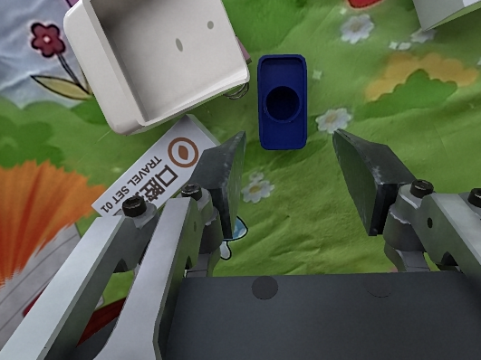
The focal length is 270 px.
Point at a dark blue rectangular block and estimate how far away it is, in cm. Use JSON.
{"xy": [273, 101], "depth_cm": 15.8}
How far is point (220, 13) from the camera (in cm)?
12.6
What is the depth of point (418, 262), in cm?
7.2
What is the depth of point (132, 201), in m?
0.067
